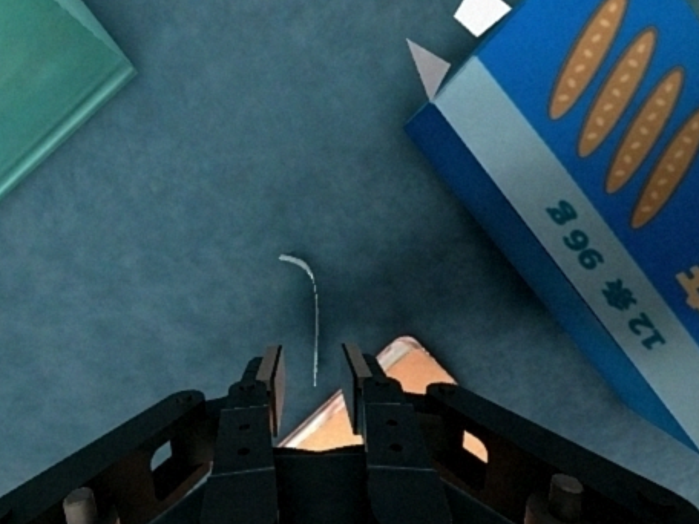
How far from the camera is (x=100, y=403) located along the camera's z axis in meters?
0.19

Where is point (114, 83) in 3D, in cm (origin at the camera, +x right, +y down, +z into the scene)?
(-11.6, -8.6, 16.6)

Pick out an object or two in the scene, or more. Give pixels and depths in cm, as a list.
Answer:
- blue cookie box (583, 86): 16.0 cm

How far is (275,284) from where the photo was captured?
0.635 ft

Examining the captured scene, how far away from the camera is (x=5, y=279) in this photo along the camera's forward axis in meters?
0.17

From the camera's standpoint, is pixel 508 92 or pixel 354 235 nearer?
pixel 508 92

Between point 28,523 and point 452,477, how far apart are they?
0.10 meters

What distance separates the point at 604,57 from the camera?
0.16 meters

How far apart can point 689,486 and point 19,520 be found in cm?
35.2

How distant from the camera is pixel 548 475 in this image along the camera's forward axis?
7.6cm

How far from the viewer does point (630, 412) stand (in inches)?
9.17

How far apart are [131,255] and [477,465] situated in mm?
188

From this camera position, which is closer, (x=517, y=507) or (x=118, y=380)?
(x=517, y=507)

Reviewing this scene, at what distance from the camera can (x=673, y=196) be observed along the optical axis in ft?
0.55

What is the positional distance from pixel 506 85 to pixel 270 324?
0.505ft

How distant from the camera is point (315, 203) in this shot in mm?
192

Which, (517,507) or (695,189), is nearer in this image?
(517,507)

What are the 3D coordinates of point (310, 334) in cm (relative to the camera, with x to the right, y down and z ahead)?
(-2.5, 4.4, 20.0)
